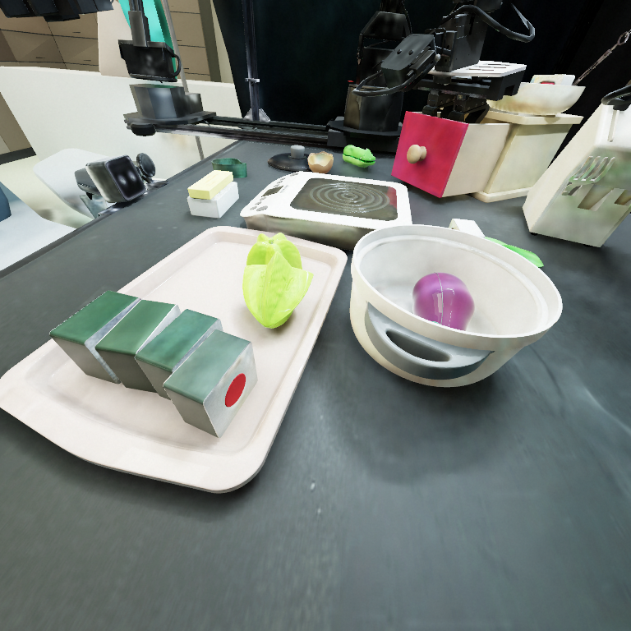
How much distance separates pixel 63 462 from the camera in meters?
0.124

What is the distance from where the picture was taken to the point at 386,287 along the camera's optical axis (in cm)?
22.6

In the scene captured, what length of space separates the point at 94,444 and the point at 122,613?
62mm

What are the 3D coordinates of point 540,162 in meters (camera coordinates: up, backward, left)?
(0.247, -0.427, -0.362)

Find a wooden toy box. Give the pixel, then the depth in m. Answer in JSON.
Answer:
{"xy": [458, 164], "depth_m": 0.366}

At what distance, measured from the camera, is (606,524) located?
0.389 feet

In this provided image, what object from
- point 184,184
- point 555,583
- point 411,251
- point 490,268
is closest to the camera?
point 555,583

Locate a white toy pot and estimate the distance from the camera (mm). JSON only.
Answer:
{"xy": [508, 323], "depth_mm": 176}

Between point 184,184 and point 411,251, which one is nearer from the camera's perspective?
point 411,251

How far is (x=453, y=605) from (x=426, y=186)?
446 mm

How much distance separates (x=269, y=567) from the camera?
102 mm

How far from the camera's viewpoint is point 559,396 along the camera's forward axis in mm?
166

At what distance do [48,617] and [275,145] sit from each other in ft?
2.428

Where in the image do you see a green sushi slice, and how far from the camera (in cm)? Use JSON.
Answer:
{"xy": [141, 323], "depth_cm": 13.7}

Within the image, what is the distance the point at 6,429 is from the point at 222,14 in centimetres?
98.2

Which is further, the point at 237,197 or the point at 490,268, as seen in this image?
the point at 237,197

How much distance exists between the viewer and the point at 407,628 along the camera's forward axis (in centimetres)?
9.3

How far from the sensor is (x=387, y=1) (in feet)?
1.625

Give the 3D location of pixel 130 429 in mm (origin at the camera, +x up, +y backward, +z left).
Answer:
(-57, -132, 92)

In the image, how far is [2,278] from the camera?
216 mm
